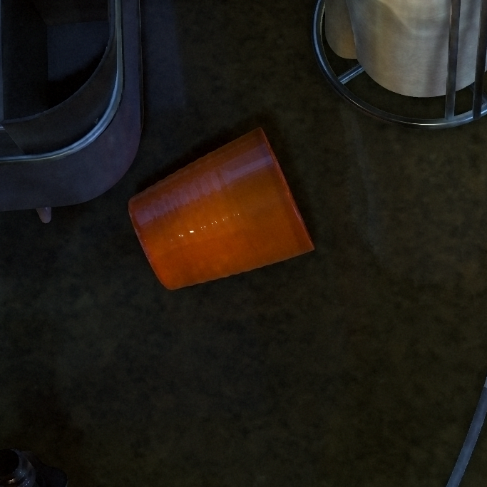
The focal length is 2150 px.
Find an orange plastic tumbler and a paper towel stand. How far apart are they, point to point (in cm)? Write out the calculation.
Orange plastic tumbler: pixel (224, 214), depth ≈ 118.7 cm
Paper towel stand: pixel (451, 66), depth ≈ 120.3 cm
Offset in the image plane ≈ 15.1 cm
Depth offset = 120.3 - 118.7 = 1.6 cm
Total distance = sqrt(offset in the image plane^2 + depth offset^2) = sqrt(15.1^2 + 1.6^2) = 15.2 cm
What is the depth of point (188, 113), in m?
1.285
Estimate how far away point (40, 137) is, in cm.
114.3
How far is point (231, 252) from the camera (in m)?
1.196
